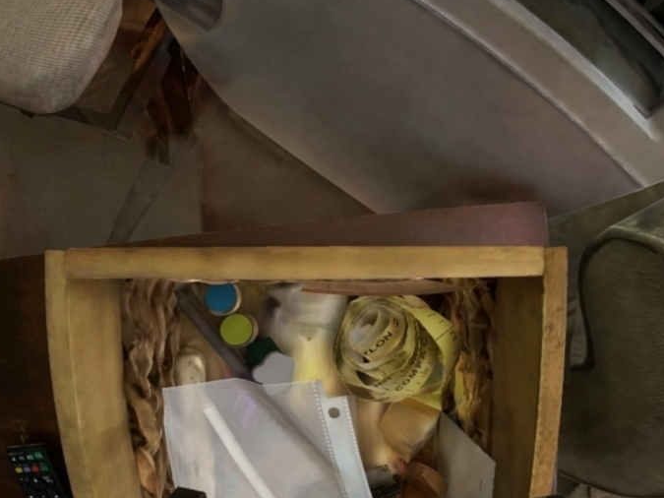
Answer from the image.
[request] Estimate the distance that separates the clear plastic sleeve at pixel column 262, row 458 and the yellow tape measure at pixel column 409, row 342. I need it in cm. No need to be exact.
[reply] 11 centimetres
[request] Does the clear plastic sleeve at pixel column 262, row 458 lie farther from the camera than the point at column 529, row 454?
[reply] Yes
[request] How far does the yellow tape measure at pixel column 409, row 342 lie from the point of view of this shot? I need it in cm. No need to be exact.
[reply] 21 centimetres
[request] Quick one: depth of the point at column 123, row 41? I need it in cm. No need to be exact.
[reply] 84 centimetres
[request] Measure how much further back the point at column 26, row 180 is relative to the point at column 391, row 436. I need it in cm. No need to be exact.
[reply] 58 centimetres
[request] How far is the point at column 25, row 152 from where the picture was taken? I need it in cm. No need to be exact.
[reply] 82 centimetres
